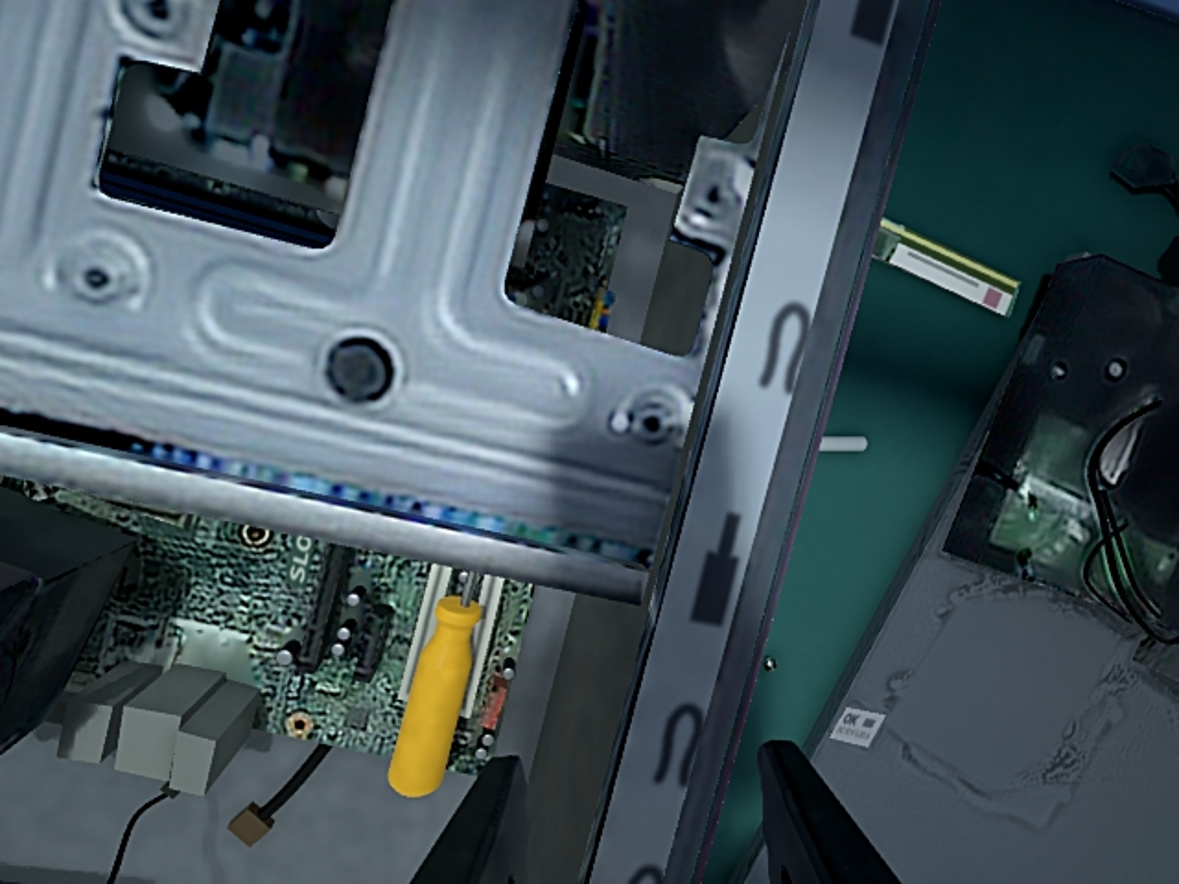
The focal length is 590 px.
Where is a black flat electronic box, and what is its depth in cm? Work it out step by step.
Location: (1010, 507)
Endpoints: (1056, 591), (1168, 283)
Size in the image = sqrt((1168 - 1056)^2 + (591 - 283)^2) = 328 px
True size ≈ 14.3 cm
Distance = focal length * true size / size in the image = 590 * 14.3 / 328 = 25.7 cm
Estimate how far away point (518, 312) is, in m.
0.106
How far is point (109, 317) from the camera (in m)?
0.096
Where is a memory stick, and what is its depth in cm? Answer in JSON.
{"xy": [958, 280], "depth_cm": 27.5}
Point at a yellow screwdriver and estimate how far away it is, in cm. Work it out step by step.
Location: (428, 757)
Endpoints: (410, 797), (460, 597)
Size in the image = sqrt((460 - 410)^2 + (797 - 597)^2) = 206 px
True size ≈ 7.4 cm
Distance = focal length * true size / size in the image = 590 * 7.4 / 206 = 21.2 cm
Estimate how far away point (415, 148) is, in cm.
10.1
